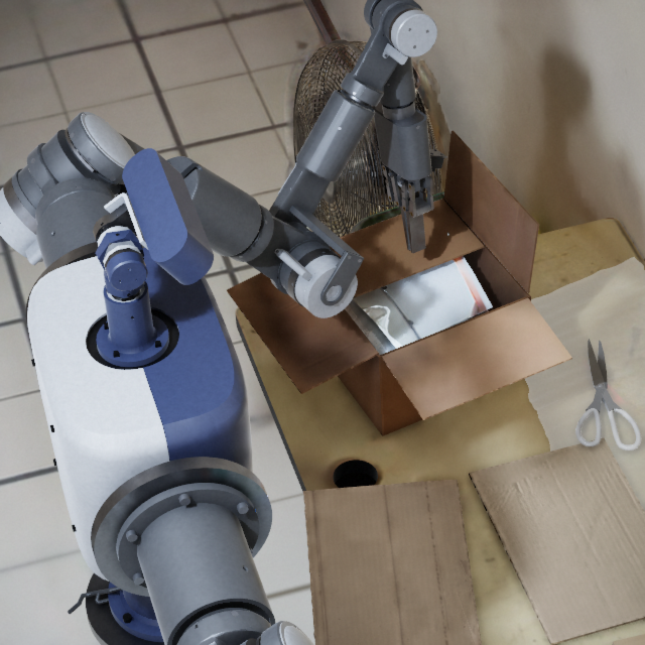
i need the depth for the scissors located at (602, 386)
approx. 2.96 m
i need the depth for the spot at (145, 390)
approx. 2.06 m
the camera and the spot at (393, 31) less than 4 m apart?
yes
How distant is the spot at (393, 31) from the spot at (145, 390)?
approx. 0.76 m
